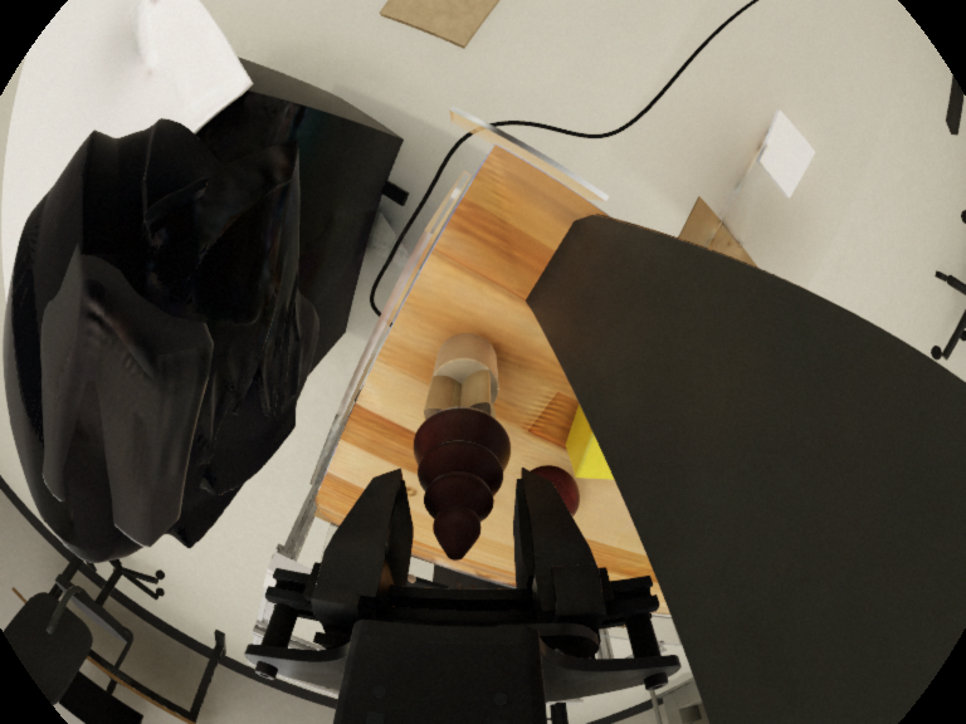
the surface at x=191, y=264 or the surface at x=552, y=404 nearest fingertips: surface at x=552, y=404
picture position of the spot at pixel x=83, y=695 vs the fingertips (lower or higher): lower
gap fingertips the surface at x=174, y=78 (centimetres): 31.7
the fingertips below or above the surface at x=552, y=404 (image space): below
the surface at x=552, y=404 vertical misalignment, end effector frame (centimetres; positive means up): -1.4
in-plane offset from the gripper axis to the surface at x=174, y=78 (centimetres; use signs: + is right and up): (-20.6, 20.4)
